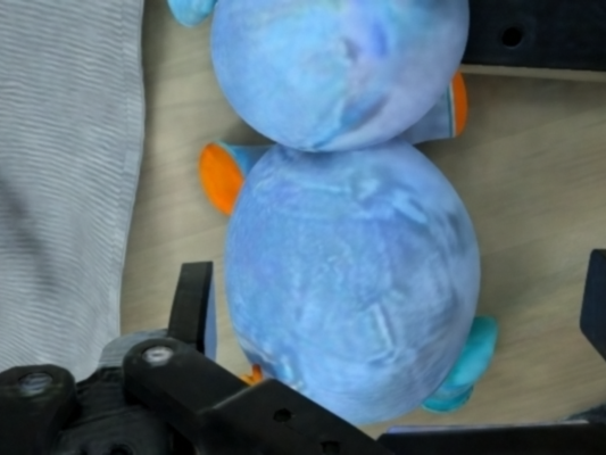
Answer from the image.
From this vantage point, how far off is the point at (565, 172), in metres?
0.380 m.
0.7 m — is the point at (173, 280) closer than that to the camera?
Yep.
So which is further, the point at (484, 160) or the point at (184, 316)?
The point at (484, 160).
